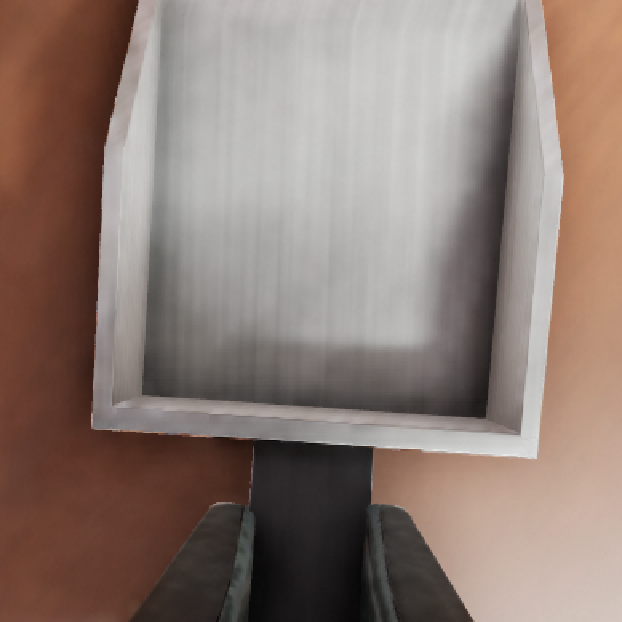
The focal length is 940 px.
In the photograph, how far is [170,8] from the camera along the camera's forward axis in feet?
0.359

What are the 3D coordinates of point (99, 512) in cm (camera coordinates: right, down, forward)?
(-2.8, 2.7, 12.1)

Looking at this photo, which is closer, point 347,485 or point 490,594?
point 347,485

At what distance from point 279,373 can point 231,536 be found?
2.7 cm

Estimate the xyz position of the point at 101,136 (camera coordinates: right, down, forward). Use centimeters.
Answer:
(-2.7, -2.2, 12.1)

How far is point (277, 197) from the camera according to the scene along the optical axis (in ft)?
0.357

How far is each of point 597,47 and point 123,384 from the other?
7.3 centimetres

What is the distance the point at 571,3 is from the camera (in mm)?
122

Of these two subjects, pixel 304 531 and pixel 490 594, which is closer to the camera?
pixel 304 531

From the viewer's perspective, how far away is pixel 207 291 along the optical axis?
0.356 feet

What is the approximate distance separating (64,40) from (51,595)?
0.234ft

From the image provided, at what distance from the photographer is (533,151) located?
0.097m

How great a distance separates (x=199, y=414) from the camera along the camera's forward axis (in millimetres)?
91

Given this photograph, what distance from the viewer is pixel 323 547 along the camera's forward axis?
3.50 inches

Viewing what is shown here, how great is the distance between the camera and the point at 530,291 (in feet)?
0.304

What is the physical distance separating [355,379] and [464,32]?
0.041 metres
